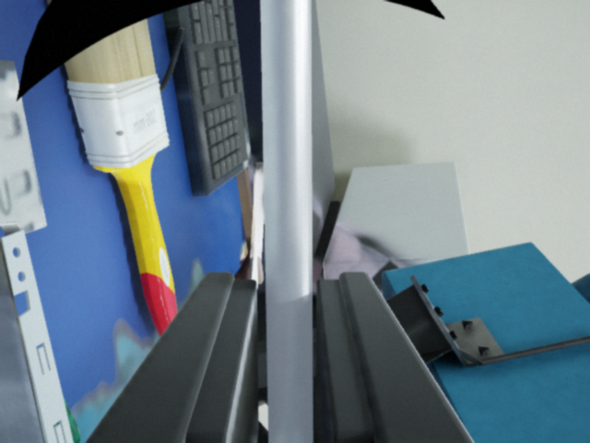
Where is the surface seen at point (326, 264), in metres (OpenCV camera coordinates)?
(0.043, 0.057, 0.866)

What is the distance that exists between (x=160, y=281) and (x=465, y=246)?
1.612ft

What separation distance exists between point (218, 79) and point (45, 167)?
1.086ft

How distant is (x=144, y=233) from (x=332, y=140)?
2.786 ft

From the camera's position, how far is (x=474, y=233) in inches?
51.65

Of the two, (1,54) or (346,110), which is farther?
(346,110)

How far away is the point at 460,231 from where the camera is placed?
2.975 feet

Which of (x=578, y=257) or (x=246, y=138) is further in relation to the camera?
(x=578, y=257)

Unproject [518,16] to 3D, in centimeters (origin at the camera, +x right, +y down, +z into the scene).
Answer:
(40.4, -37.0, 116.7)

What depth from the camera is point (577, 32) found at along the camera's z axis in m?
1.16

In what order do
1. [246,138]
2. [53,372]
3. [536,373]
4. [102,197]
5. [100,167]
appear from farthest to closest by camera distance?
[246,138] > [102,197] > [100,167] > [536,373] > [53,372]

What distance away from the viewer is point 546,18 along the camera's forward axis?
1.16 m

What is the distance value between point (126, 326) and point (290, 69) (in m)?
0.43

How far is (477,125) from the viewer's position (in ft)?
4.07

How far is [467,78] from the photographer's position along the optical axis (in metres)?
1.22

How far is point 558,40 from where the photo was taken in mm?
1171

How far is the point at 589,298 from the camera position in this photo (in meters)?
0.44
